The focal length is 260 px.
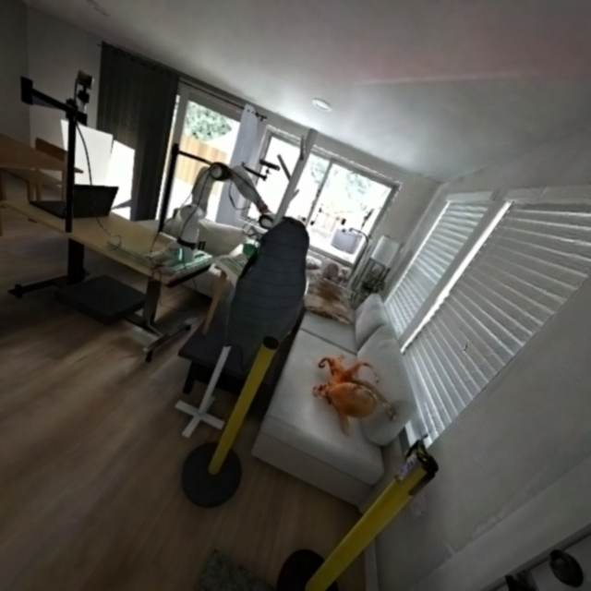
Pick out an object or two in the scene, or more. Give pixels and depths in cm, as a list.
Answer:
- dark jacket (254, 318): 117.7 cm

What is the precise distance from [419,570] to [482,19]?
7.069ft

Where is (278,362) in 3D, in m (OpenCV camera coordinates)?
(-0.165, 0.646, 2.481)

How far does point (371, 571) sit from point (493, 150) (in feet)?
8.63

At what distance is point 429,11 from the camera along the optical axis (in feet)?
3.35

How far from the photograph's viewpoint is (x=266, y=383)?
1.60 m

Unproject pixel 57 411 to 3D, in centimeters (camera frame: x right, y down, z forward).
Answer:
(-130.3, 63.5, 140.8)

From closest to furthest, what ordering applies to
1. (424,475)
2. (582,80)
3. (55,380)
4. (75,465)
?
(424,475)
(582,80)
(75,465)
(55,380)

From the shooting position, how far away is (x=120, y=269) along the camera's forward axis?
2.82m

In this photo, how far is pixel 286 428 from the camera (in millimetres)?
1393

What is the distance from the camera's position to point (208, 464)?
4.681ft

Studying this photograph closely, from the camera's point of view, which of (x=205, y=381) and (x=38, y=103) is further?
(x=205, y=381)

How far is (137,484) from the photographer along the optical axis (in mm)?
1268

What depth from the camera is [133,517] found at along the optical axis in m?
1.16

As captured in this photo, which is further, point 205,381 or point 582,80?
point 205,381

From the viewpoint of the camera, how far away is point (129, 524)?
1139mm

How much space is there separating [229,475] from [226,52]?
3.06 meters

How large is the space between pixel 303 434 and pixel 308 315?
4.490 feet
